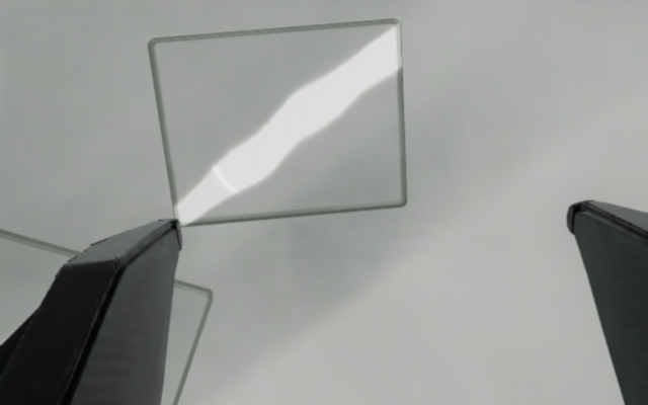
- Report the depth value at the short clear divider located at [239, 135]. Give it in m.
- 0.142 m
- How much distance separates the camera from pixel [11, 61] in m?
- 0.136 m
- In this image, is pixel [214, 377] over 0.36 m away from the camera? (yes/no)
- no
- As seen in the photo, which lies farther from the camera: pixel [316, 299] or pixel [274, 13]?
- pixel [316, 299]
